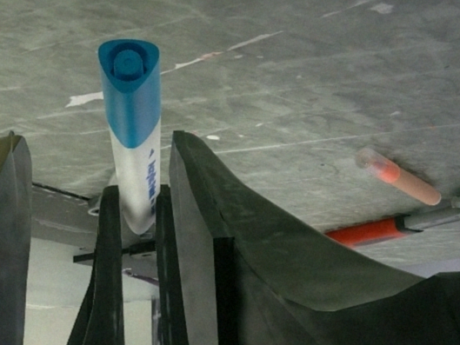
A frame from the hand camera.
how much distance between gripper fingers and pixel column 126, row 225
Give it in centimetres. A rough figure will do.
~44 cm
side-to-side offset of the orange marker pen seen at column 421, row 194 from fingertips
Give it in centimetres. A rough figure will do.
right 20 cm
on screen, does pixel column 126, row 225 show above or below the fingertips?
below
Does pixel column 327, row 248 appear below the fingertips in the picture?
yes
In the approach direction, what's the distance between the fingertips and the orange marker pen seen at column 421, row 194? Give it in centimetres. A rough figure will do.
~14 cm
